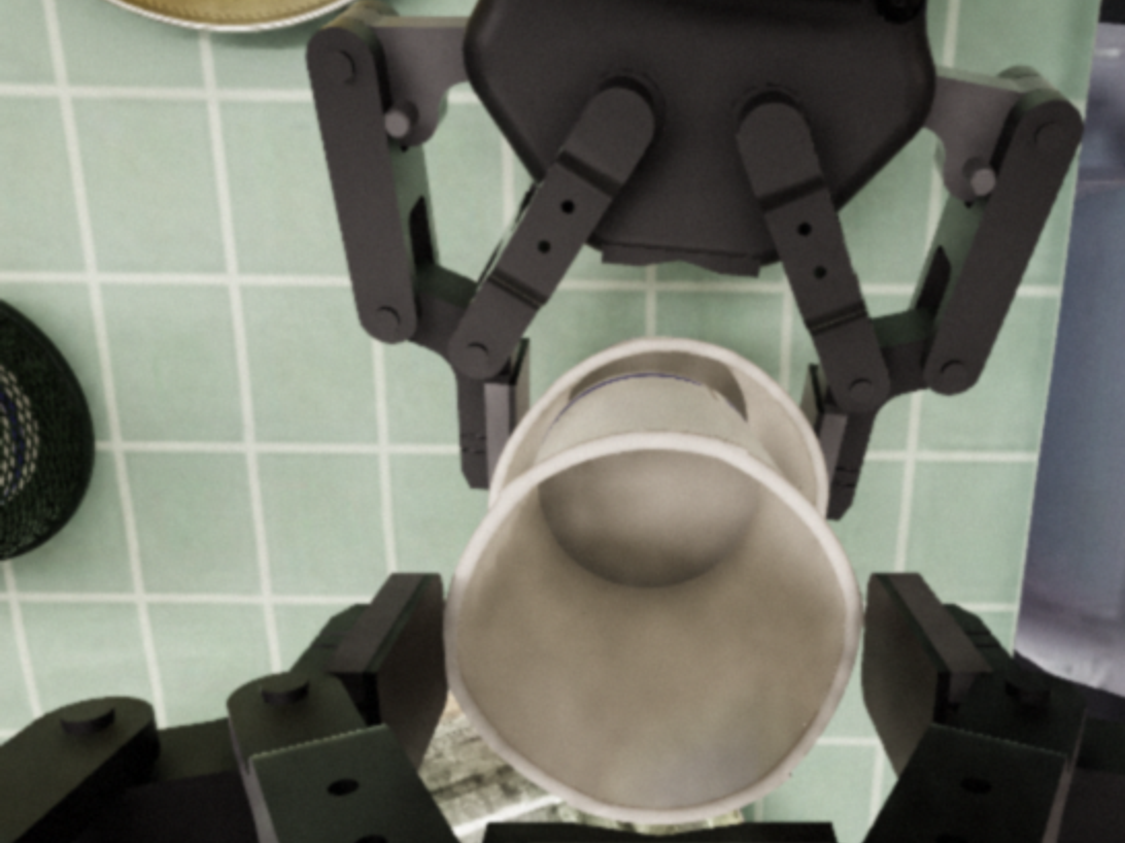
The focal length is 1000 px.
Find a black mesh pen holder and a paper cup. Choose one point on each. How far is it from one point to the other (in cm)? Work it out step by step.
Black mesh pen holder: at (75, 452), depth ≈ 28.6 cm
Paper cup: at (763, 619), depth ≈ 19.9 cm
Offset in the image plane ≈ 19.2 cm
Depth offset = 28.6 - 19.9 = 8.7 cm
Total distance = √(offset in the image plane² + depth offset²) = √(19.2² + 8.7²) = 21.1 cm
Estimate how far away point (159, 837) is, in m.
0.103
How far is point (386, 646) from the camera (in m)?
0.124
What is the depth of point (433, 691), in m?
0.147
